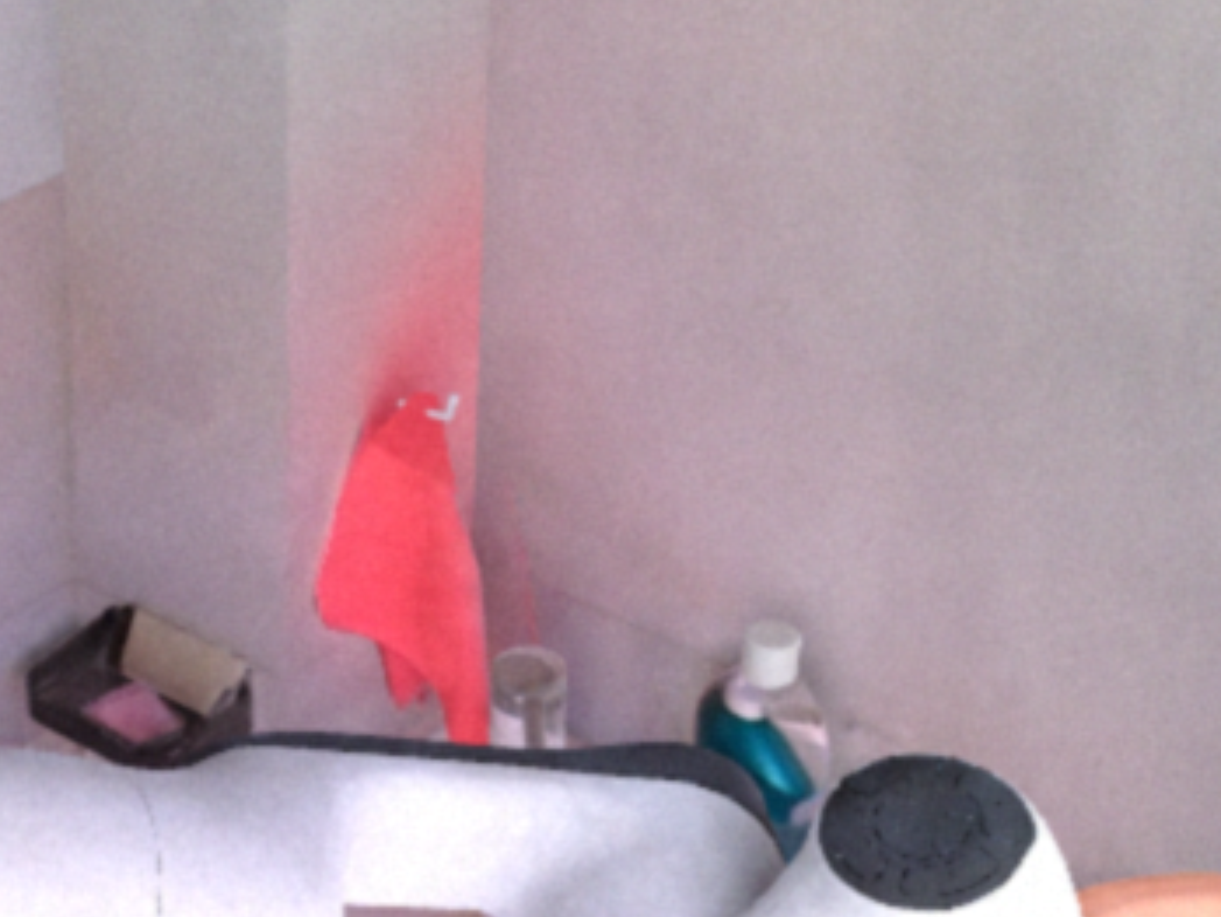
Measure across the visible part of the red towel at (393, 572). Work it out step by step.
Real size: about 10.1 cm
Endpoints: (318, 578), (478, 566)
Size in pixels = sqrt((478 - 318)^2 + (578 - 566)^2) = 160 px
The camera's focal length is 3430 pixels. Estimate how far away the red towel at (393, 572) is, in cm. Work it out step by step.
Depth = focal length * real size / size in pixels = 3430 * 10.1 / 160 = 216.5 cm
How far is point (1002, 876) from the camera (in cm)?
112.0
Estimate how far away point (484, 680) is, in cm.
217.6
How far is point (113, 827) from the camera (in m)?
1.021
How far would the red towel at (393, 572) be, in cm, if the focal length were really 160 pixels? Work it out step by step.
Depth = focal length * real size / size in pixels = 160 * 10.1 / 160 = 10.1 cm
